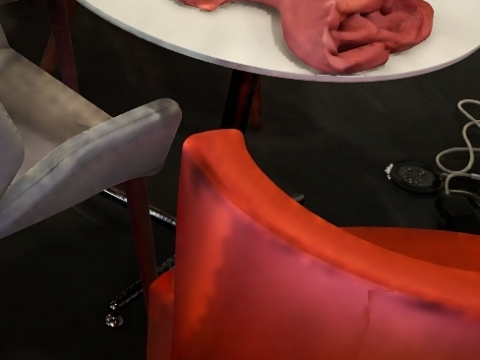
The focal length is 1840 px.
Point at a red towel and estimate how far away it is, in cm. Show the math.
Pixel: (347, 26)
Endpoints: (180, 1), (431, 6)
Span in the image = √((431 − 180)² + (6 − 1)²) = 251 px
Real span ≈ 46.4 cm
Distance = focal length × real span ÷ span in the image = 1840 × 46.4 ÷ 251 = 340.1 cm
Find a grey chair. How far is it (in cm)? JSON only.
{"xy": [21, 159], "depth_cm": 296.7}
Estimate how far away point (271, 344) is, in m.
2.74
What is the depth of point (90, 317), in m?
3.63
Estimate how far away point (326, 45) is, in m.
3.08
